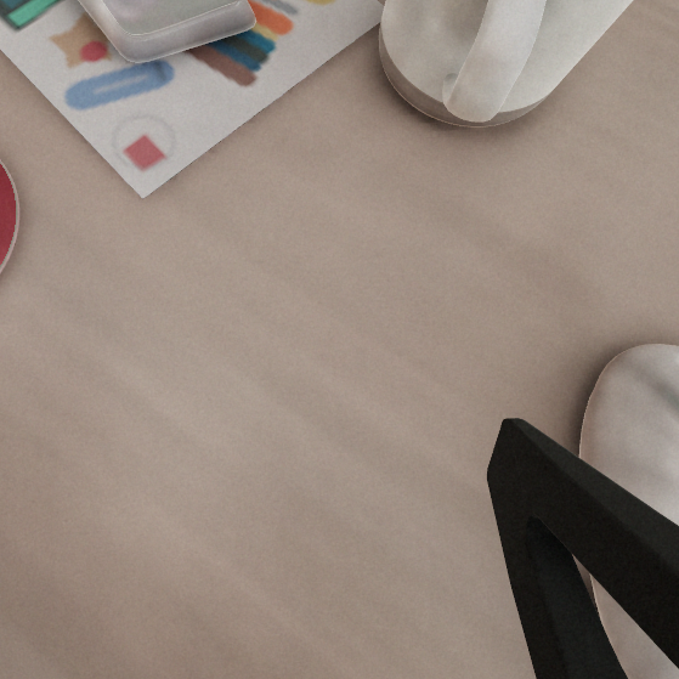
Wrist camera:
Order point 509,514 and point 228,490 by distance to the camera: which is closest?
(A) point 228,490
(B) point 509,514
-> (B) point 509,514
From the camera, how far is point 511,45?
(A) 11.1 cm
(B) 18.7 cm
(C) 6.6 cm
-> (B) 18.7 cm
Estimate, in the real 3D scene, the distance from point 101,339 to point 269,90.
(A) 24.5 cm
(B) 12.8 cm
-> (B) 12.8 cm
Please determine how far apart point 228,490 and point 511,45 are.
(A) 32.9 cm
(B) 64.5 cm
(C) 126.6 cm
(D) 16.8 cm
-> (D) 16.8 cm
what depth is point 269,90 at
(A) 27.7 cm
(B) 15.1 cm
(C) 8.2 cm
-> (A) 27.7 cm
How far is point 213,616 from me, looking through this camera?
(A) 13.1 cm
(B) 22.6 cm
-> (B) 22.6 cm
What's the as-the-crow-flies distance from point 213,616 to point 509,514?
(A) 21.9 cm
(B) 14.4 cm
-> (B) 14.4 cm
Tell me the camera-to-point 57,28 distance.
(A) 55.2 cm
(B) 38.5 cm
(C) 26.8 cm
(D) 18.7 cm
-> (C) 26.8 cm
